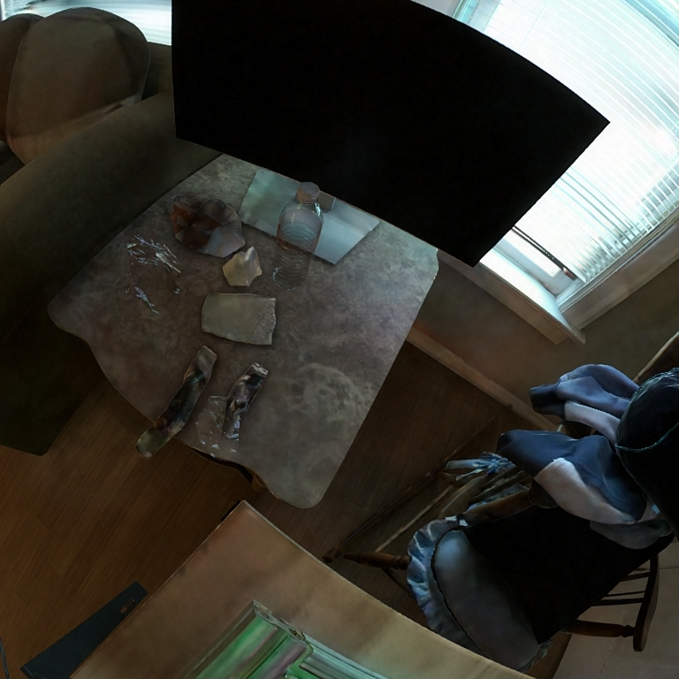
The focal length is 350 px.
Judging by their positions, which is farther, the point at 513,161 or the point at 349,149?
the point at 349,149

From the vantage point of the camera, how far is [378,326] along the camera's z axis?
0.589m

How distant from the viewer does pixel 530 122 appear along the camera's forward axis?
0.324m

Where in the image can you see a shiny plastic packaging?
(218,437)

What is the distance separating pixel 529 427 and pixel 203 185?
138.5 centimetres

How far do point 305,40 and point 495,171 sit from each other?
12.20 inches

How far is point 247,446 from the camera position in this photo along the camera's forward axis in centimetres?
44.8

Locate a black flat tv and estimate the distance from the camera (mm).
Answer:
(431, 139), 406 mm

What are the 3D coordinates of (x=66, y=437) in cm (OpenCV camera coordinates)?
(-82.7, 29.6, 79.9)

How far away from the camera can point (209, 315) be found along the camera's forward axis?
0.506 meters

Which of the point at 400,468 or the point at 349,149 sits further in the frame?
the point at 400,468

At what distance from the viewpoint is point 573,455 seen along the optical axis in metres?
0.385

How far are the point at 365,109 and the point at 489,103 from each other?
165mm

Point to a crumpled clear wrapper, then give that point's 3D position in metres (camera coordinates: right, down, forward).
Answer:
(147, 266), at (-0.282, -0.107, 0.450)

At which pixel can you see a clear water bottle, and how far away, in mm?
(290, 257), 494 mm

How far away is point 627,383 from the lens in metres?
0.464

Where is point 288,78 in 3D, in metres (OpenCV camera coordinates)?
(-0.071, -0.365, 0.387)

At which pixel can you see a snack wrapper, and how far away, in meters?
(193, 220), 0.566 meters

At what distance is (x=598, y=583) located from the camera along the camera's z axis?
409 millimetres

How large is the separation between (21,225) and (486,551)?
95.7 centimetres

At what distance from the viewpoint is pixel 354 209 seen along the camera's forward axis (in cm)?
69.9

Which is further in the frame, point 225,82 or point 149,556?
point 149,556
